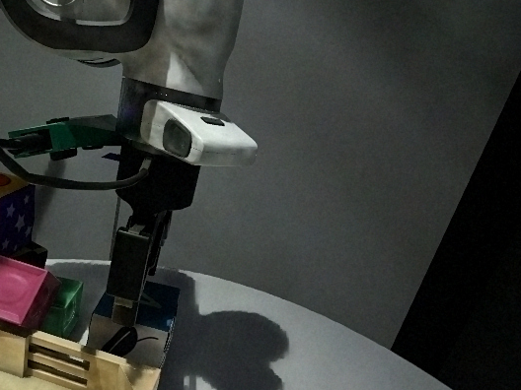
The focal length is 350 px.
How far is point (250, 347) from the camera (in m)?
0.467
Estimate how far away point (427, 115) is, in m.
0.919
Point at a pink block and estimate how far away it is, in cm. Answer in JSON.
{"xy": [26, 286], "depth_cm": 33.4}
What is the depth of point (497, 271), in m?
0.978
